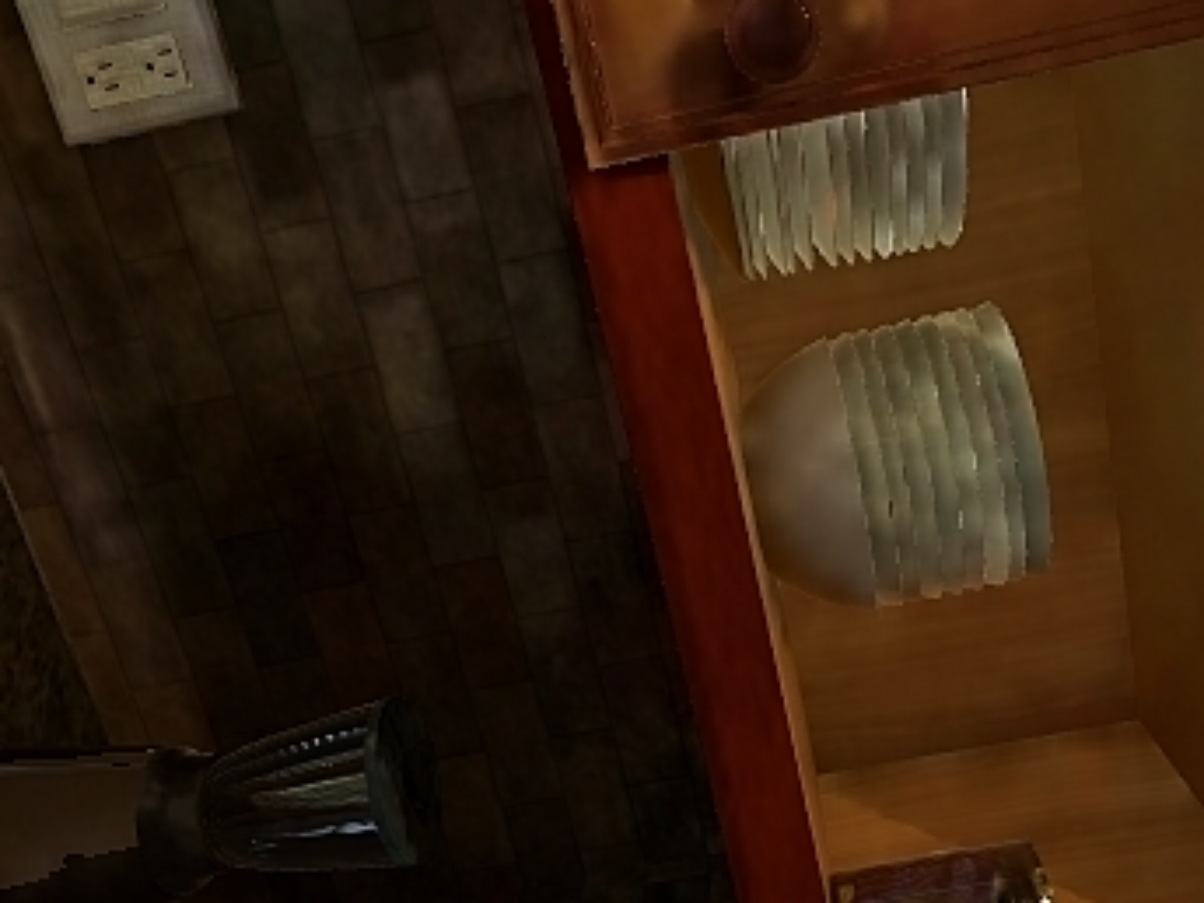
In real life, the blender jug seen at (x=337, y=820) is about 142 mm long.
The estimated width of the blender jug seen at (x=337, y=820) is 89 mm.
Measured from the camera, the farther of the bowl seen at (x=810, y=414) and the blender jug seen at (x=337, y=820) is the blender jug.
The estimated depth of the blender seen at (x=71, y=824) from the camera is 717 mm.
